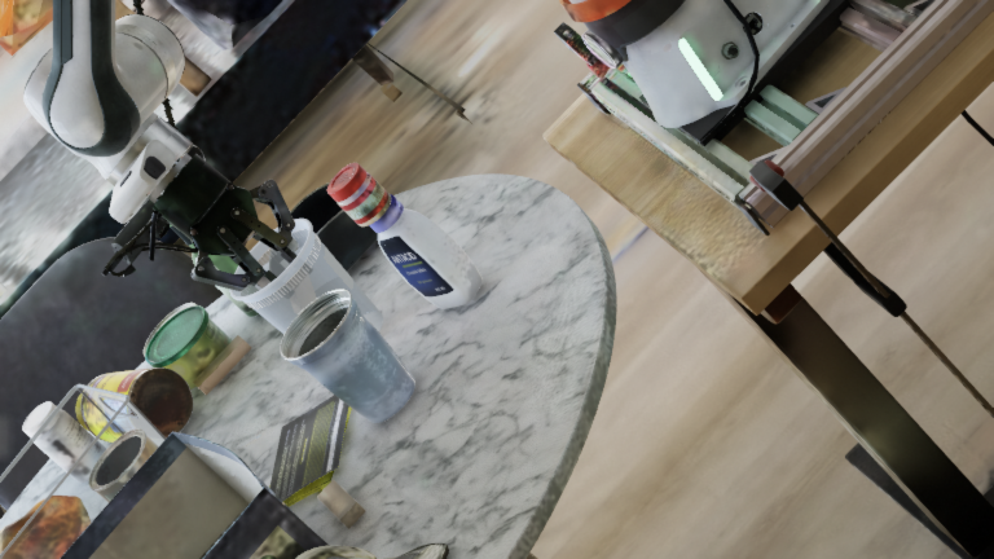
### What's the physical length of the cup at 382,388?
0.14 m

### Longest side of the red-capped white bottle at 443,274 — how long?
0.12 m

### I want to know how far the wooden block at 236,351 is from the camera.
3.19 m

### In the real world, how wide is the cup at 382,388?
0.08 m

